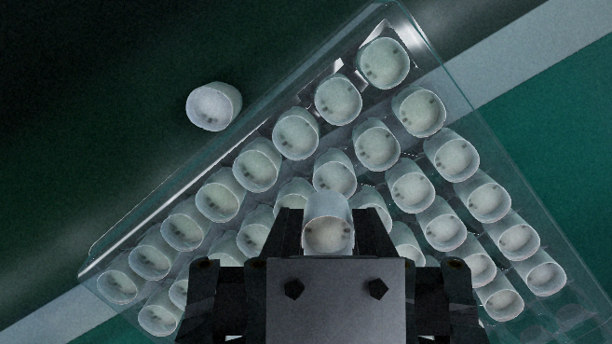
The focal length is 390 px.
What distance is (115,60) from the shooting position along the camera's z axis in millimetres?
284

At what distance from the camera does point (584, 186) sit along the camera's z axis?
0.981ft

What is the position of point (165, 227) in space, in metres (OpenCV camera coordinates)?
(-0.101, 0.040, 0.287)

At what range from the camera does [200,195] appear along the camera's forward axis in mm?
281

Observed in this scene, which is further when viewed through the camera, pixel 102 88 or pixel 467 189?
pixel 102 88

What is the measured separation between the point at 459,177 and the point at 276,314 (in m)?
0.218

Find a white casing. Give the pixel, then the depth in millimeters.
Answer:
(384, 51), 245 millimeters

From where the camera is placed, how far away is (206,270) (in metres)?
0.143

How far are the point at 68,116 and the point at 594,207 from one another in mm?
412

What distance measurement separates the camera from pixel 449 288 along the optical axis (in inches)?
5.16

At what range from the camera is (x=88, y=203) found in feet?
1.060

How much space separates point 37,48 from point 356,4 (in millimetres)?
223

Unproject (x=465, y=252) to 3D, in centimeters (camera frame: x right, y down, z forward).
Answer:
(11.7, 5.9, 28.2)

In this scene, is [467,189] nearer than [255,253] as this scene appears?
Yes

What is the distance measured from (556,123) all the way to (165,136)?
29.2 cm

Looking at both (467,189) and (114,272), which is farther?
(114,272)

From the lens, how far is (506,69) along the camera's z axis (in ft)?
0.895

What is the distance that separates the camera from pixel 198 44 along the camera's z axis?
0.278m
